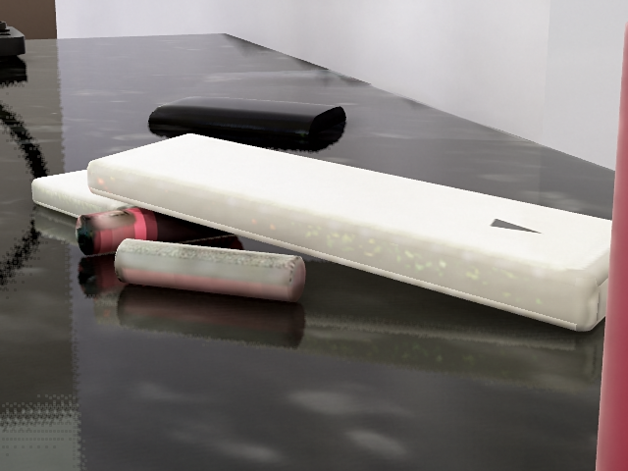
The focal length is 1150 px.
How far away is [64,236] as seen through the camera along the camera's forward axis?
0.307 m

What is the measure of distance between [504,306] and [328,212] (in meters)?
0.047

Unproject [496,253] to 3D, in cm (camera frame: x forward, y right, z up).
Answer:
(24.3, 3.9, -0.4)

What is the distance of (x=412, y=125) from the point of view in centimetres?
46.8

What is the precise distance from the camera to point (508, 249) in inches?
9.69

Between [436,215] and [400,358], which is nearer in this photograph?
[400,358]

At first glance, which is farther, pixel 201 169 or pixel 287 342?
pixel 201 169

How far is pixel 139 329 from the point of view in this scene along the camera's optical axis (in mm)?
240

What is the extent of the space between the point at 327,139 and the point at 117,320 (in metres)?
0.205

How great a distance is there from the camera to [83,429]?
0.636 feet

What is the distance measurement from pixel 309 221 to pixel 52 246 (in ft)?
0.248

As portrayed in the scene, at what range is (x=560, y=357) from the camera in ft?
0.742

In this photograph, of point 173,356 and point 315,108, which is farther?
point 315,108

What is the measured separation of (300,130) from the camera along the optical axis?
1.447 feet

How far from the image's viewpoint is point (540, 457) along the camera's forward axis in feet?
0.606

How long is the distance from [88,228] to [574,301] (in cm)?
12.0

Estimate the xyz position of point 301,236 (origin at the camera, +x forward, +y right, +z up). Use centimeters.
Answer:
(26.5, -0.3, 0.0)
